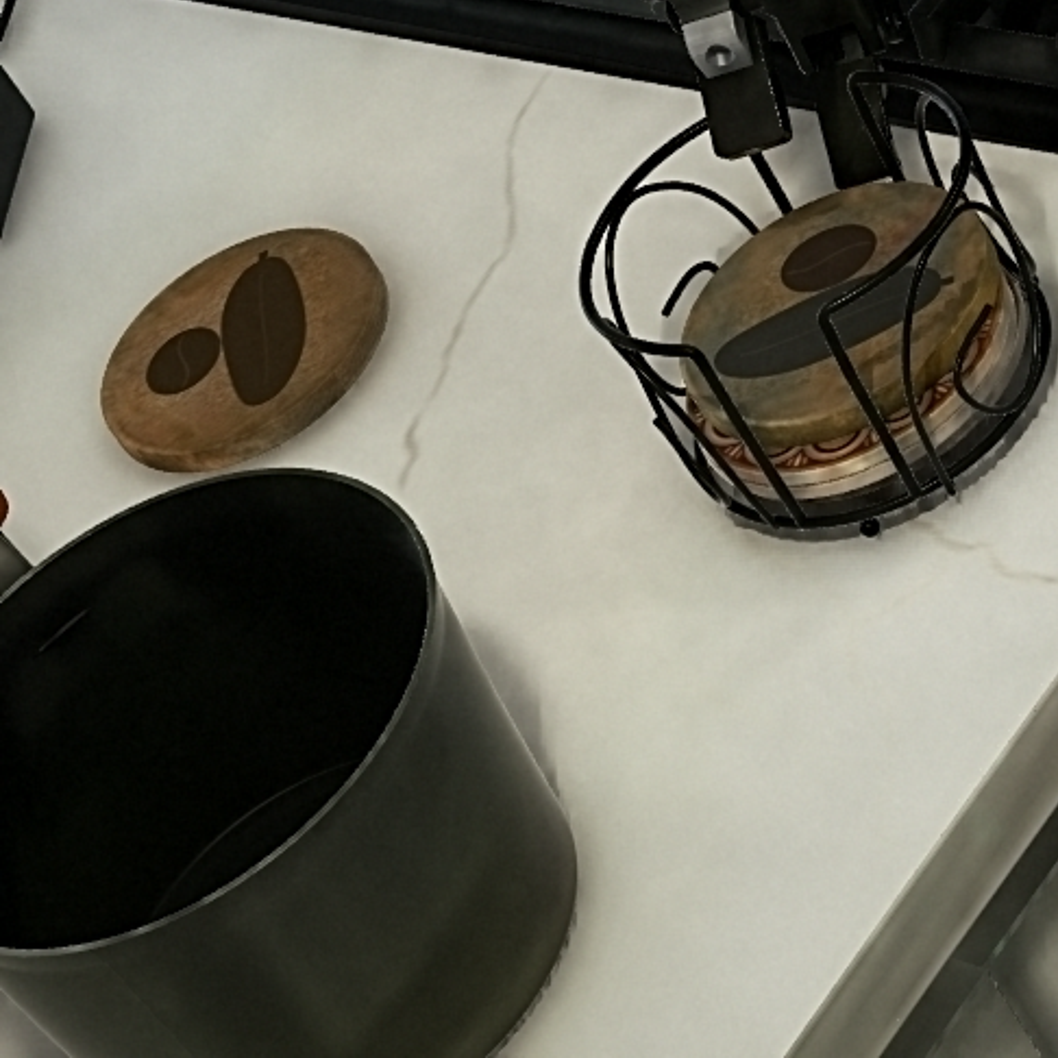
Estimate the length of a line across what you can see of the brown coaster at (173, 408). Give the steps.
Real span: about 10.0 cm
Edge pixels: (115, 436), (375, 263)
Apparent span = sqrt((375 - 115)^2 + (436 - 263)^2) = 312 px
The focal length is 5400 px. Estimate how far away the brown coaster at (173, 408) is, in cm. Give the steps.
Distance from the camera = focal length * real span / apparent span = 5400 * 10.0 / 312 = 173.1 cm
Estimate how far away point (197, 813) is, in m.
1.566
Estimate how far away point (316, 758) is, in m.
1.570
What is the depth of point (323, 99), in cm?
183.3
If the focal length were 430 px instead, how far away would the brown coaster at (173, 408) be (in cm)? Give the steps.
Distance from the camera = focal length * real span / apparent span = 430 * 10.0 / 312 = 13.8 cm
